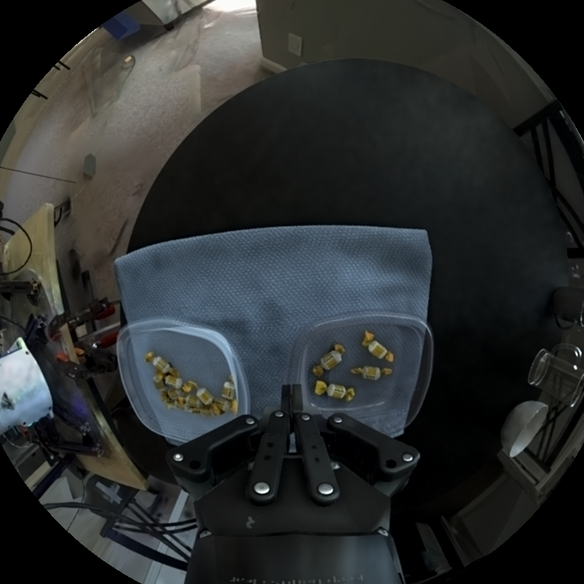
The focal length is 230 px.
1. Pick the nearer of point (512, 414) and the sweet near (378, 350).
The sweet near (378, 350) is closer.
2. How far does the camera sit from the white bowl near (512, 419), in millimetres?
The depth is 289 mm.
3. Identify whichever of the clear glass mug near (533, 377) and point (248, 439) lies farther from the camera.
the clear glass mug near (533, 377)
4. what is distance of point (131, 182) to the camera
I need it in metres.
I'd say 0.929 m.
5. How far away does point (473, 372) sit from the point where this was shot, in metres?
Maybe 0.301 m.
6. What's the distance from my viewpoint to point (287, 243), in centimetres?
Depth: 25.8 cm.
